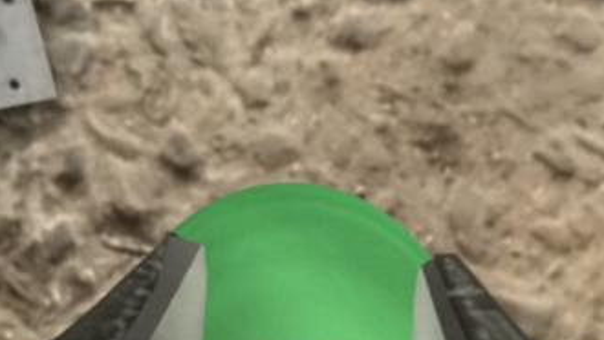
Depth of the spot at (x=553, y=159) from the viewer in inches?
Answer: 19.0 inches, roughly.
What's the camera's distance to the spot at (x=22, y=212) in inches?
Answer: I'd say 18.6 inches.
What's the camera depth reading for the spot at (x=107, y=260) in inches?
Answer: It's 18.6 inches away.
How far into the scene is the spot at (x=116, y=143), counting from the camera in inches?
Answer: Somewhere near 18.7 inches.
Is the camera closer to the spot at (x=568, y=271) than to the spot at (x=467, y=311)? Return a boolean.
Answer: false
Along the viewing direction, how far away is the spot at (x=180, y=13) in inches?
Answer: The depth is 18.9 inches.
